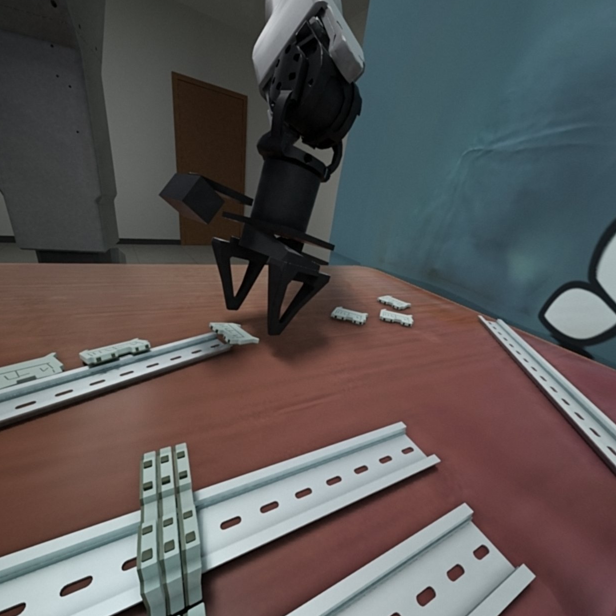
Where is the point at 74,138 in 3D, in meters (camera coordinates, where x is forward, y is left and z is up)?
(0.578, 0.484, 0.350)

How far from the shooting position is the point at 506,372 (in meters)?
0.31

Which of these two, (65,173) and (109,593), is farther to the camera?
(65,173)

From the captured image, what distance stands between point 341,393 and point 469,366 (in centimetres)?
17.0

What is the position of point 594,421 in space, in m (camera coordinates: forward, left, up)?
(0.243, -0.253, -0.100)

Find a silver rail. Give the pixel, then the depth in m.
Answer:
(6,398), 0.185 m

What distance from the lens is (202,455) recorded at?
6.56 inches

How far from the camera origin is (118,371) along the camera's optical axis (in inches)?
8.97

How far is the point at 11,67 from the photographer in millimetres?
513

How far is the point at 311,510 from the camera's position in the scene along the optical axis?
0.14 meters

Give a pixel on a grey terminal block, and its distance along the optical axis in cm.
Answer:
[233, 333], 28.8 cm

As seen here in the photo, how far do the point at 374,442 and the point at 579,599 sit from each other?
108 mm

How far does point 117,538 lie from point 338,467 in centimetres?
11.4

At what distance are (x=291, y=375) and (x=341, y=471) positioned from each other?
0.10m

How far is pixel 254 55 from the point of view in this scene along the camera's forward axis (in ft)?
0.98

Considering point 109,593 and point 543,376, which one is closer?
point 109,593

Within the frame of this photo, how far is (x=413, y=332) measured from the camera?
380 millimetres

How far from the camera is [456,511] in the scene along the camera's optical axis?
5.73 inches

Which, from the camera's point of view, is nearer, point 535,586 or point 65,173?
point 535,586
